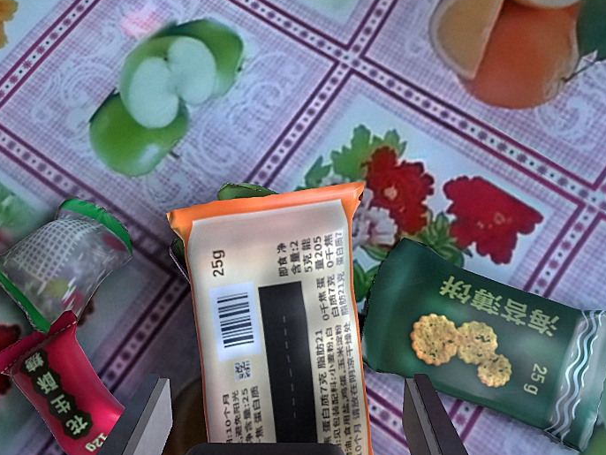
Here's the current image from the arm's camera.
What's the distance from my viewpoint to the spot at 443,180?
23 centimeters.

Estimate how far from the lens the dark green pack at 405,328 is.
21 centimeters.

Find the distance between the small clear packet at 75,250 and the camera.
21 centimeters.

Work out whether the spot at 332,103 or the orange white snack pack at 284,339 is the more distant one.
The spot at 332,103.

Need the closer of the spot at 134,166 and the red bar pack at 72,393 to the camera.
The red bar pack at 72,393.

